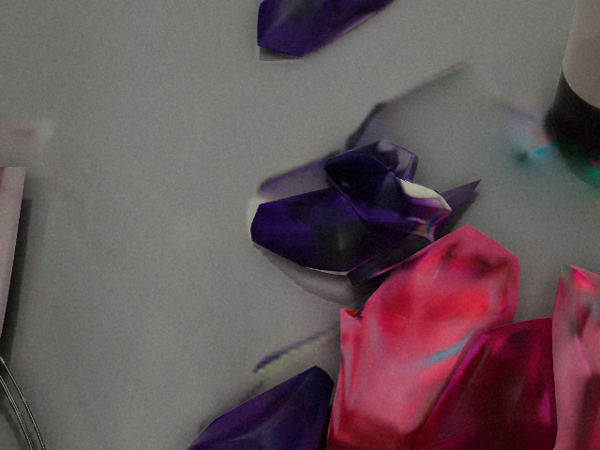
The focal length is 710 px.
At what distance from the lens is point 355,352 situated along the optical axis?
29.4 cm

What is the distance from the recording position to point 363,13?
0.423m

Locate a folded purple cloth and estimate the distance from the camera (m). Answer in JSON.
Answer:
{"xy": [339, 242], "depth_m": 0.326}

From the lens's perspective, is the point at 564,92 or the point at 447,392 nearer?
the point at 447,392

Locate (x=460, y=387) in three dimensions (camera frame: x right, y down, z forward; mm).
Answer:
(61, 62, 269)

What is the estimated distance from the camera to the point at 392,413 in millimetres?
274

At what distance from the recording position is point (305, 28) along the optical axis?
409 millimetres

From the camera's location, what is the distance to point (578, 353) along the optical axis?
0.284m

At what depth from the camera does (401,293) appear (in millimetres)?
293

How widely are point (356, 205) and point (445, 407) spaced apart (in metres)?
0.107

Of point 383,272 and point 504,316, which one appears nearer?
point 504,316

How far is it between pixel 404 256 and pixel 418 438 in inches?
3.71

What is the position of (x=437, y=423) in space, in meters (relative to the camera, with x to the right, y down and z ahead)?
(0.051, 0.074, 0.265)

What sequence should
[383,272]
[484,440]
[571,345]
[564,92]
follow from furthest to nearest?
[564,92], [383,272], [571,345], [484,440]

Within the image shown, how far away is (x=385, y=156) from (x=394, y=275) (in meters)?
0.067

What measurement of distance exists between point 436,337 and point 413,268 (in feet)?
0.101

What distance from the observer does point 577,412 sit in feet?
0.892

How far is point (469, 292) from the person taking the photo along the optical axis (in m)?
0.290
